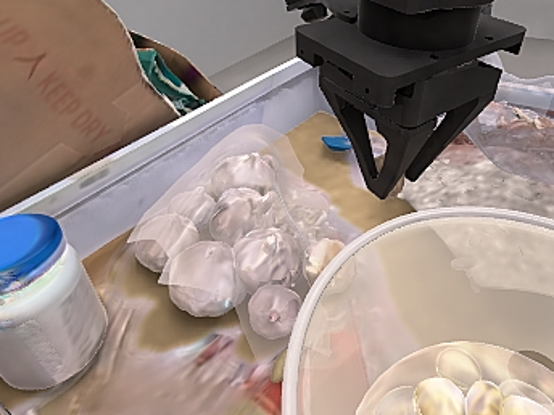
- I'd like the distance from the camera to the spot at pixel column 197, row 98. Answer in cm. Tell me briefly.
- 40.7 cm or so.
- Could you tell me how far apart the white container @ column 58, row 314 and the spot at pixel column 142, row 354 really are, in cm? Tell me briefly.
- approx 7.2 cm
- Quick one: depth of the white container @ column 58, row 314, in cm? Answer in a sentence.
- I'd estimate 26.6 cm.
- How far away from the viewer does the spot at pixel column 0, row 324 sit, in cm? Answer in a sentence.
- That's 25.0 cm.
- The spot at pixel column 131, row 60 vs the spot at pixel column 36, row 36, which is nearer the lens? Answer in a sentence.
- It's the spot at pixel column 36, row 36.
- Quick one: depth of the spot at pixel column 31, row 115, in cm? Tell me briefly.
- 28.5 cm, roughly.
